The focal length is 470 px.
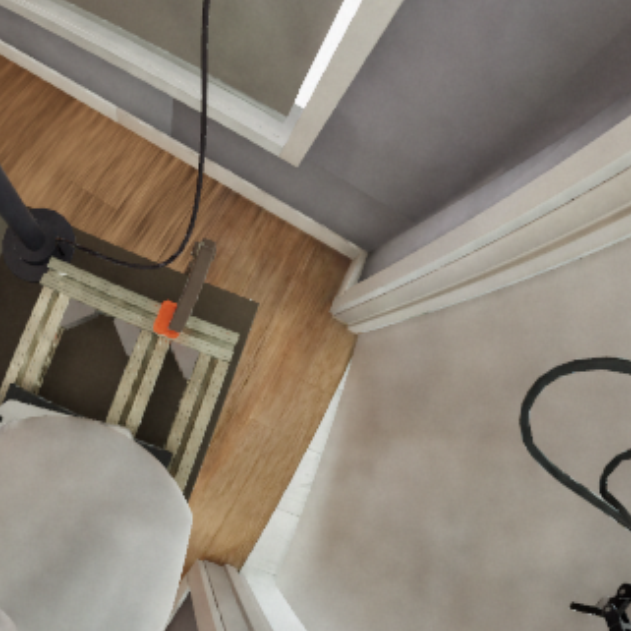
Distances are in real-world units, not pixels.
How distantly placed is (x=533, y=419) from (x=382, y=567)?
1.405ft

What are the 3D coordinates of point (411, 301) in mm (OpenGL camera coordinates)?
(224, 28, -1077)

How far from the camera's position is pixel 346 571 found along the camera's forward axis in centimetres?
93.8

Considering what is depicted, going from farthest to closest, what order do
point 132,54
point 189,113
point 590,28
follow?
1. point 189,113
2. point 132,54
3. point 590,28

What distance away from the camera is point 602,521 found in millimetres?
450

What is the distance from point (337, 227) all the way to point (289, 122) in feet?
1.24

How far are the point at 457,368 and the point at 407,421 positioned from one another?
0.574 feet

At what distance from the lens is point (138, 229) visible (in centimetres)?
127.7

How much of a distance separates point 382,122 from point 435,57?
0.701 ft

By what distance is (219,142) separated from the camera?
3.826 feet

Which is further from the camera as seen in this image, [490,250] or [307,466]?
[307,466]

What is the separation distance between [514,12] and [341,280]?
40.39 inches

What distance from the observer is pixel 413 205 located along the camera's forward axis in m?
1.06

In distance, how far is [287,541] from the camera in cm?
129.0

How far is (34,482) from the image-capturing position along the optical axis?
0.14m

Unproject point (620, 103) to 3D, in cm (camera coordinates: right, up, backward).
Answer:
(45.7, 27.5, -53.1)

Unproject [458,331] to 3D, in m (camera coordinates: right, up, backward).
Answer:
(0.287, -0.039, -0.913)

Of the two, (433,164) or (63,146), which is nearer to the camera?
(433,164)

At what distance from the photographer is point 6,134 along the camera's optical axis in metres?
1.16

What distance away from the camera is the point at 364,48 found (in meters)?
0.65

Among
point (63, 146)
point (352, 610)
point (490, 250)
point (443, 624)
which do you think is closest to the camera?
point (443, 624)

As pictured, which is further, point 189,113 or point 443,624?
point 189,113

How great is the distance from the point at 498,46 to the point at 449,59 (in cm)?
8.9
